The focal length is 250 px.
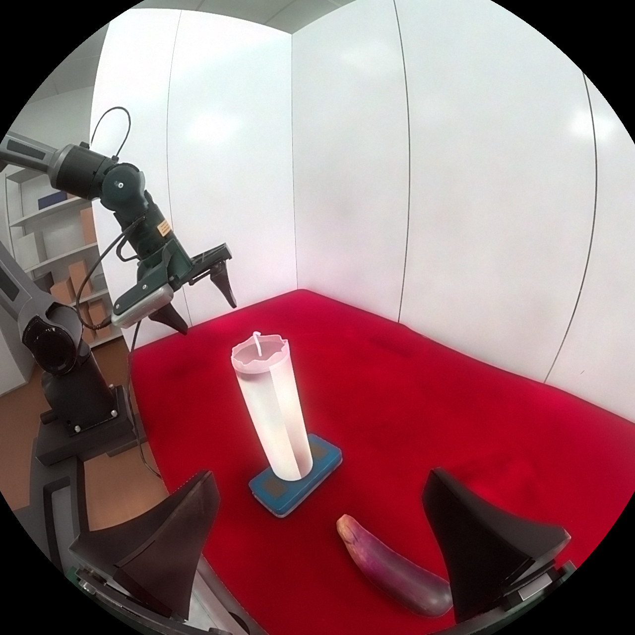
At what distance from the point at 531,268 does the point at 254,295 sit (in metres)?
0.755

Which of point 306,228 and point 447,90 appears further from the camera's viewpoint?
point 306,228

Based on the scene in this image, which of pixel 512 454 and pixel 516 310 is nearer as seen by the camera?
pixel 512 454

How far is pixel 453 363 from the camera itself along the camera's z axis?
1.498 feet

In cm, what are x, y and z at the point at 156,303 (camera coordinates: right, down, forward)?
(-17.6, -1.5, 23.3)

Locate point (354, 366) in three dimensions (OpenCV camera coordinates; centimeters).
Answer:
(7.2, 9.4, 47.0)

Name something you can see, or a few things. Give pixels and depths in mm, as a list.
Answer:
- purple eggplant [409, 583]: 114 mm
- white cylinder [255, 359]: 195 mm

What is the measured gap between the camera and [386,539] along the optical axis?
184 millimetres

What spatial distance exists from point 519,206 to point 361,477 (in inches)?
20.54

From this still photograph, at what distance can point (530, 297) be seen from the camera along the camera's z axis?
364mm

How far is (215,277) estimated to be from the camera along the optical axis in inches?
11.95

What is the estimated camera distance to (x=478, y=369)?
0.431m

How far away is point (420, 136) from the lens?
40.8 centimetres

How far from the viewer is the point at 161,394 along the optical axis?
0.387 meters

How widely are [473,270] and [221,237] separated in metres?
0.641

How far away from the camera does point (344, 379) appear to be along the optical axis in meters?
0.437

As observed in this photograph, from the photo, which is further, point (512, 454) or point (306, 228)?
point (306, 228)

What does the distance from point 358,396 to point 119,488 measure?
1284 mm
